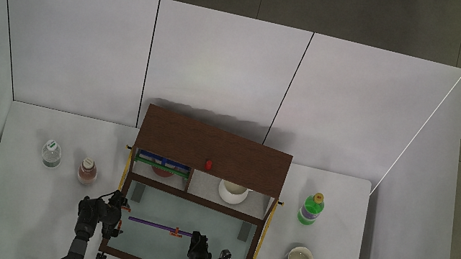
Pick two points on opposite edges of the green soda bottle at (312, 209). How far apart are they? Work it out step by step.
Physical size ~ 6.2 cm
Edges: (303, 203), (319, 214)
Apparent size = sqrt((319 - 303)**2 + (214 - 203)**2) = 19 px
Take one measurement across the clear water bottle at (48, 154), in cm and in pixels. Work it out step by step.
Physical size ~ 6.0 cm
Edges: (41, 154), (61, 154)
Apparent size = 61 - 41 = 20 px
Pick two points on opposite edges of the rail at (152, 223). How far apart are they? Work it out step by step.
Physical size ~ 14.9 cm
Edges: (128, 217), (175, 230)
Apparent size = sqrt((175 - 128)**2 + (230 - 217)**2) = 49 px
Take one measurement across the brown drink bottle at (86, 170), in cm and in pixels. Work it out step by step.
Physical size ~ 5.8 cm
Edges: (78, 170), (97, 170)
Apparent size = 97 - 78 = 19 px
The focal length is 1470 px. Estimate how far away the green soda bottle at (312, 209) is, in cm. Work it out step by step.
Distance = focal length * physical size / apparent size = 1470 * 6.2 / 19 = 479.7 cm
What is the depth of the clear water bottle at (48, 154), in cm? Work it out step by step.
Distance = focal length * physical size / apparent size = 1470 * 6.0 / 20 = 441.0 cm
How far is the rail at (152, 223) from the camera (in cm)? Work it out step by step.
Distance = focal length * physical size / apparent size = 1470 * 14.9 / 49 = 447.0 cm
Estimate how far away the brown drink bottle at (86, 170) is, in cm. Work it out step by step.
Distance = focal length * physical size / apparent size = 1470 * 5.8 / 19 = 448.7 cm
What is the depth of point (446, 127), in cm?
391.4
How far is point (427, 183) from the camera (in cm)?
404.0
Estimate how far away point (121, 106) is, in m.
4.582
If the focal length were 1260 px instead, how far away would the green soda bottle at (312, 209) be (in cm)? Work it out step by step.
Distance = focal length * physical size / apparent size = 1260 * 6.2 / 19 = 411.2 cm
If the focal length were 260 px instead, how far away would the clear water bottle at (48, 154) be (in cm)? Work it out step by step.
Distance = focal length * physical size / apparent size = 260 * 6.0 / 20 = 78.0 cm
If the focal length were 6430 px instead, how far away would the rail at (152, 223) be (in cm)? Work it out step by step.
Distance = focal length * physical size / apparent size = 6430 * 14.9 / 49 = 1955.2 cm
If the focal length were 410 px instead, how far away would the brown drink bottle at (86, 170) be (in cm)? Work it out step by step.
Distance = focal length * physical size / apparent size = 410 * 5.8 / 19 = 125.2 cm
